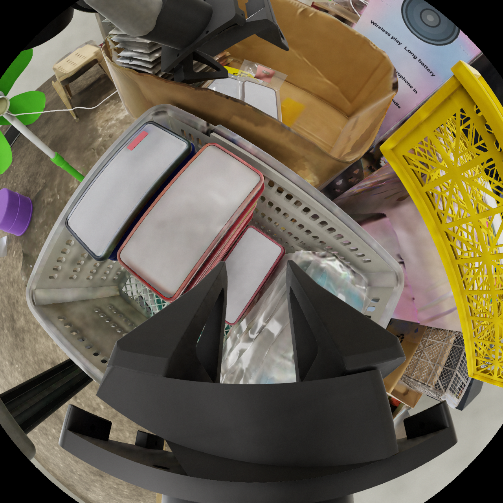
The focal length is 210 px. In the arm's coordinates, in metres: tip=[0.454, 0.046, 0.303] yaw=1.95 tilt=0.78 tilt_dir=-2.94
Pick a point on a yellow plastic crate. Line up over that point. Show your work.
Yellow plastic crate: pixel (435, 116)
Where the gripper would land: (232, 274)
Error right in the picture ≈ 0.135 m
Error up in the picture ≈ 0.109 m
Picture right, in the arm's axes = (cos(yaw), sin(yaw)) = (cos(1.95), sin(1.95)) = (-0.370, 0.929)
Picture up, in the arm's axes = (-sin(yaw), cos(yaw)) = (-0.929, -0.370)
Move = error right * picture right + error up * picture up = 0.135 * (-0.370, 0.929) + 0.109 * (-0.929, -0.370) = (-0.151, 0.085) m
Goal = tip + move = (0.454, 0.046) + (-0.151, 0.085) = (0.303, 0.131) m
Length of the move = sqrt((-0.151)^2 + 0.085^2) = 0.173 m
Lined up to begin with (within 0.02 m)? 0.173 >= 0.02, so no
